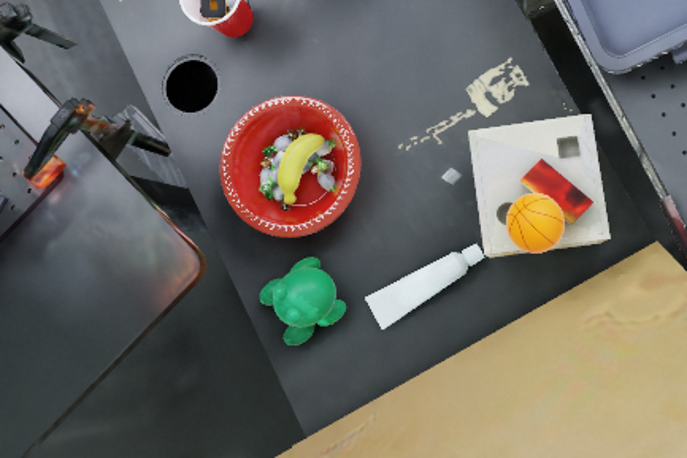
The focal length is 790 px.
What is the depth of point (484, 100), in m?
1.021
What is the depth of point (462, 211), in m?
1.003
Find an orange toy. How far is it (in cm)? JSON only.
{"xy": [540, 235], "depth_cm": 80.7}
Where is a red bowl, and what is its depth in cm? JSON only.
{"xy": [248, 133], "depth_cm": 100.3}
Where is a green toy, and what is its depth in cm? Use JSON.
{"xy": [302, 286], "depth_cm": 93.7}
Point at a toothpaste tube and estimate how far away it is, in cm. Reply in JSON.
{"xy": [416, 293], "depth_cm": 97.8}
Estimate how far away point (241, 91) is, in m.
1.053
